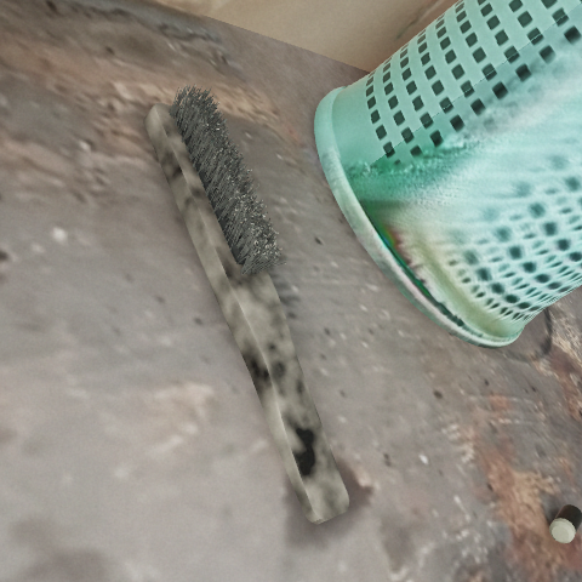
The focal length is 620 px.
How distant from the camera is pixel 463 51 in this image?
1.257ft

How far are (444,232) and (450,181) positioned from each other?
0.033 meters

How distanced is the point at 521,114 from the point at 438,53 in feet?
0.245

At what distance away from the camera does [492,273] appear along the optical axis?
1.330ft

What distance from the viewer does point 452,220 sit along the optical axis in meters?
0.392

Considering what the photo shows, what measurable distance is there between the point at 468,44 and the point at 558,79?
63 millimetres

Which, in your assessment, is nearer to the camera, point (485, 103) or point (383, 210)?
point (485, 103)

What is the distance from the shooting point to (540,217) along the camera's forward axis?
377mm

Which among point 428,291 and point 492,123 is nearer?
point 492,123

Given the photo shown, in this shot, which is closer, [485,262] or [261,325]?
[261,325]

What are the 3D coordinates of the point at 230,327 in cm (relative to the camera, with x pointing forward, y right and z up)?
(28.2, -2.7, -1.7)

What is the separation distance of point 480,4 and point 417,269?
17.0 centimetres

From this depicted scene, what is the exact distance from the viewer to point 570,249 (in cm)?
39.2

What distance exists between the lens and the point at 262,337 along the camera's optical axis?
27.8cm

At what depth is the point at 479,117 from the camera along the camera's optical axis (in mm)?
372

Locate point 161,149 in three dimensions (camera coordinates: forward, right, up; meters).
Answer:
(0.312, -0.065, 0.071)

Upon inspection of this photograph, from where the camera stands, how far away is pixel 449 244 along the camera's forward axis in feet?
1.310
